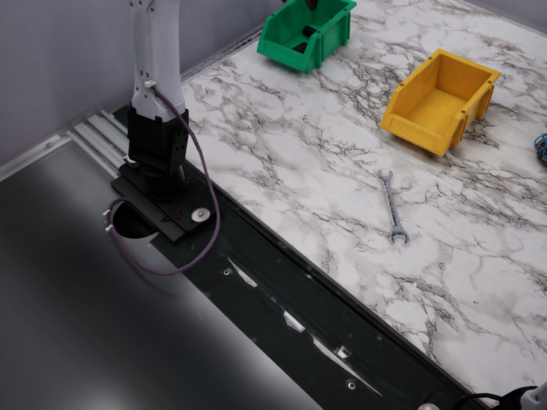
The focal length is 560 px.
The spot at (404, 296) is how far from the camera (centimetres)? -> 78.0 cm.
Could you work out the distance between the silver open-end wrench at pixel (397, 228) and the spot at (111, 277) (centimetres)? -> 43.4 cm.
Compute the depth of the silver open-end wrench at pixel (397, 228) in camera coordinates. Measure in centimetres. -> 84.7 cm.
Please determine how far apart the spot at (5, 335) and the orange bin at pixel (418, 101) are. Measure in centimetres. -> 77.1 cm.
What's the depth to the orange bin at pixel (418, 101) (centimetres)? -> 101.3 cm.
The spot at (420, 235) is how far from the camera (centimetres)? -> 84.2 cm.
